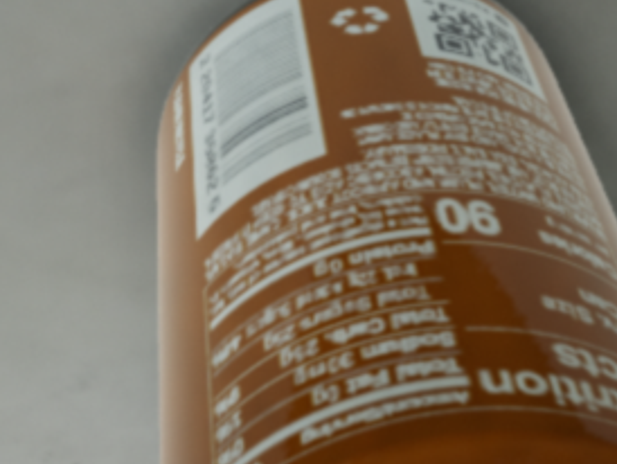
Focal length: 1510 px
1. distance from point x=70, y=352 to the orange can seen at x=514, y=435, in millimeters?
Approx. 126 millimeters.
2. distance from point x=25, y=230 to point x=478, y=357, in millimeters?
Approx. 108 millimeters.
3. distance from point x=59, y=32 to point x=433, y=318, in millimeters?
Approx. 89 millimeters.
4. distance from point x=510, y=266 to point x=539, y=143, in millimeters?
Approx. 29 millimeters.
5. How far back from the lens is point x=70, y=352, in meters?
Approx. 0.240 meters.
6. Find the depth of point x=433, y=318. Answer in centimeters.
Approx. 13.9 centimeters.
